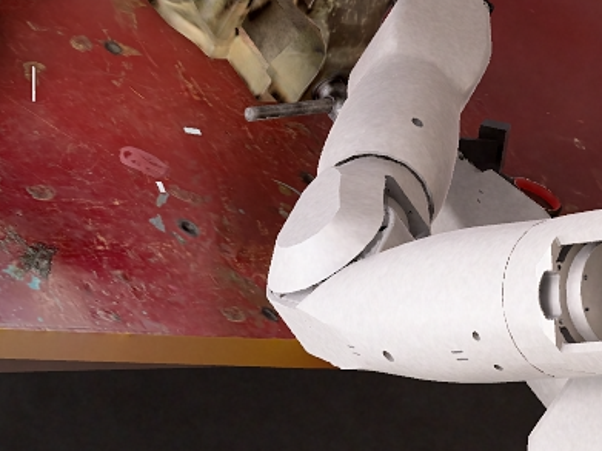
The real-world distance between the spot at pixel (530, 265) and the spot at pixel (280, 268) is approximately 0.3 metres.
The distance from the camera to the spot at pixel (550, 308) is 2.9 metres.
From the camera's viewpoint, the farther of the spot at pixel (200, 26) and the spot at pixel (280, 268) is the spot at pixel (200, 26).
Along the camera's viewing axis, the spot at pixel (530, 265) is 2.9 metres out.
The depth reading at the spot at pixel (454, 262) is 3.0 metres.
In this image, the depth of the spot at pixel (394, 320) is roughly 3.0 metres.
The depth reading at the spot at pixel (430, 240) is 3.0 metres.
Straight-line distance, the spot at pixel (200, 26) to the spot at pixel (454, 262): 0.9 metres.
